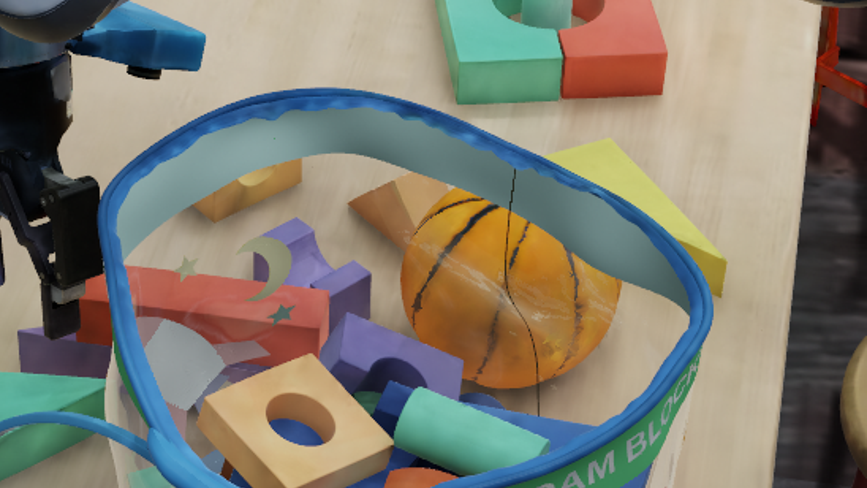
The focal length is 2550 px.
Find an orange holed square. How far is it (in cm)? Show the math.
Position in the image: (348, 439)
Edges: (245, 379), (344, 487)
Size in the image = √((344 - 245)² + (487 - 379)²) = 147 px
Actual size ≈ 7.9 cm
Distance = focal length × actual size / size in the image = 2550 × 7.9 / 147 = 137.0 cm
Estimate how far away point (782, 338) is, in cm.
164.5
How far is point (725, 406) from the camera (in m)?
1.59
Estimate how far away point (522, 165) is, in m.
1.29
